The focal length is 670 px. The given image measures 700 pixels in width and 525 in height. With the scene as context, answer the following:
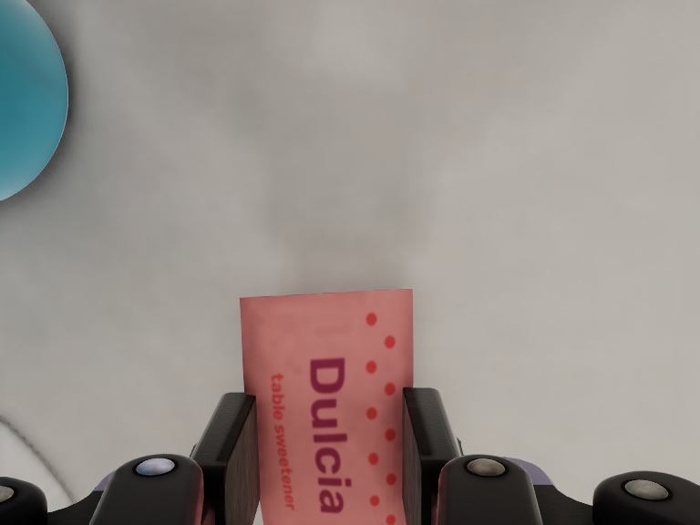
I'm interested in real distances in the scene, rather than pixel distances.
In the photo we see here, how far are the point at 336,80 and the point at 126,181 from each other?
62mm

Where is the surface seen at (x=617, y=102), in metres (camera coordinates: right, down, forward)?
(0.069, -0.041, 0.171)

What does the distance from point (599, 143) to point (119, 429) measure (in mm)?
152

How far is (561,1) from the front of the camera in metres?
0.169

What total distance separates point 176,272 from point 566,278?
0.105m

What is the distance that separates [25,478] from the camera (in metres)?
0.186

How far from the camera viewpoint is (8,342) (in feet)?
0.608

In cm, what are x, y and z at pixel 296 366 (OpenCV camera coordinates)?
(-1.0, 1.9, 12.4)

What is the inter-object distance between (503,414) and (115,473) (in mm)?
122

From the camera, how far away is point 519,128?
0.568ft

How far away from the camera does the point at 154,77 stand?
17.5cm

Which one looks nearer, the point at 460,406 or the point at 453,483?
the point at 453,483

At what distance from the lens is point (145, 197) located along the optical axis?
0.588 feet

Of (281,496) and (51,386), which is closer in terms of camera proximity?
(281,496)

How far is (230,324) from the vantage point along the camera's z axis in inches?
7.17

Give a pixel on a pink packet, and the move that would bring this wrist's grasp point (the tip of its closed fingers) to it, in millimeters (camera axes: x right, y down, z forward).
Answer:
[321, 356], offset (-2, -17, -8)

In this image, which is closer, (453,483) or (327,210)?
(453,483)

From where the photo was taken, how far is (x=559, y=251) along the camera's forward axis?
17.6 cm
